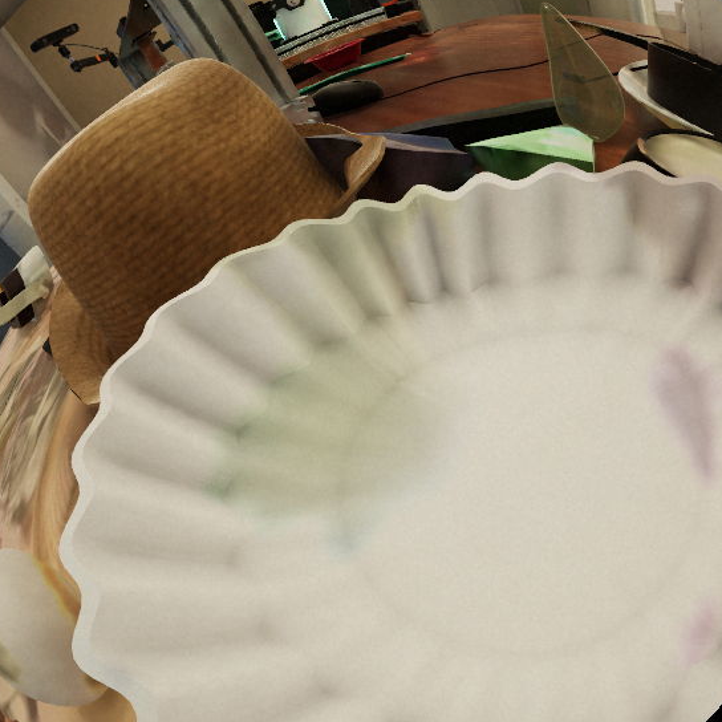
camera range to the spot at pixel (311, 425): 3 in
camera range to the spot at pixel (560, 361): 3 in
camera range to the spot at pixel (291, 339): 3 in
